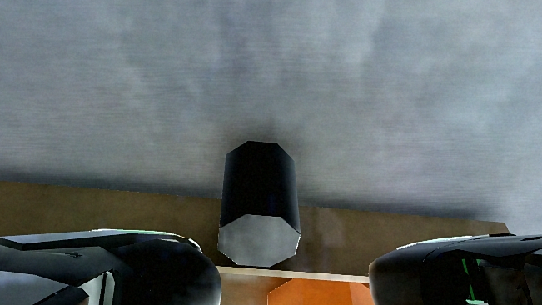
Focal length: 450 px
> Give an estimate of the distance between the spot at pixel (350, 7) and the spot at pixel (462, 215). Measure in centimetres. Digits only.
9
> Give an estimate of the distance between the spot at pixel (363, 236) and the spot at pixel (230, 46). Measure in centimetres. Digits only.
7
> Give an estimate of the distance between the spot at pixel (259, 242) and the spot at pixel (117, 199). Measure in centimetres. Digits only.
6
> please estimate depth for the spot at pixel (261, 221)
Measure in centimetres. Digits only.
11
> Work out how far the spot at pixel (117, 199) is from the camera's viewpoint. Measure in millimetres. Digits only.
145
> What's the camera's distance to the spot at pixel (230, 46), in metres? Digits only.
0.12
